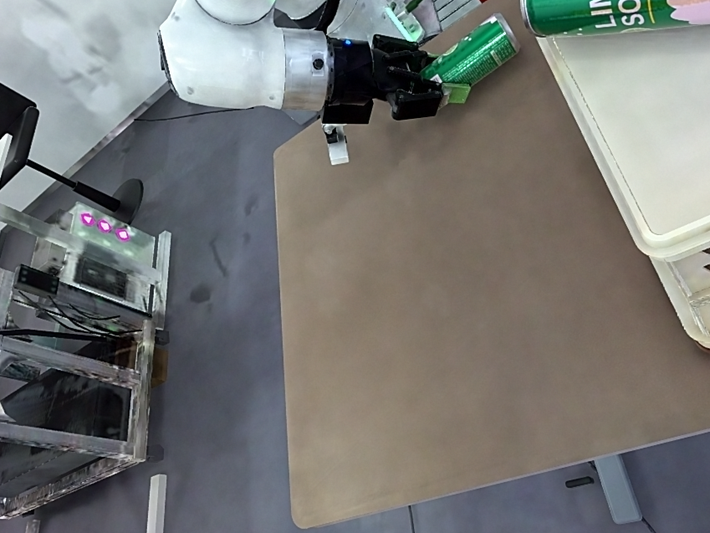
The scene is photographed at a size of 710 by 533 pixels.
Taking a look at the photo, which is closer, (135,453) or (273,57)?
(273,57)

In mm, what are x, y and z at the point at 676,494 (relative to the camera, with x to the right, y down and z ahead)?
(669, 473, 1151)

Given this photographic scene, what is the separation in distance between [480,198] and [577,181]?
0.355ft

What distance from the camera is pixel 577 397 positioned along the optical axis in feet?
1.620

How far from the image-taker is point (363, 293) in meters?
0.700

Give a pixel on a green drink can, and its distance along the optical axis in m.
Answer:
(487, 36), 0.655 m

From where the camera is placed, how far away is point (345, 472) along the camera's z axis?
2.013ft

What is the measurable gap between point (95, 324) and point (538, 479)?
1753mm

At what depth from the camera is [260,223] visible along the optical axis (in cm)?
243.5

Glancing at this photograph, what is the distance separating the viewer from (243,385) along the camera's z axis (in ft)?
6.906

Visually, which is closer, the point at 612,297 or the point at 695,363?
the point at 695,363

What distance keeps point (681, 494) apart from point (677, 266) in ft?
3.500

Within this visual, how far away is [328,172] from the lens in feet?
2.741

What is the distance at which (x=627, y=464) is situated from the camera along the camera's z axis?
122.6cm

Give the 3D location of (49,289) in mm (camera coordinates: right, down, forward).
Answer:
(-1142, 88, 2085)

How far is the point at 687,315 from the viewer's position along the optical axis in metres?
0.424

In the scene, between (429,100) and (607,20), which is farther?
(429,100)

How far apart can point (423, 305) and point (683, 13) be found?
1.274 ft
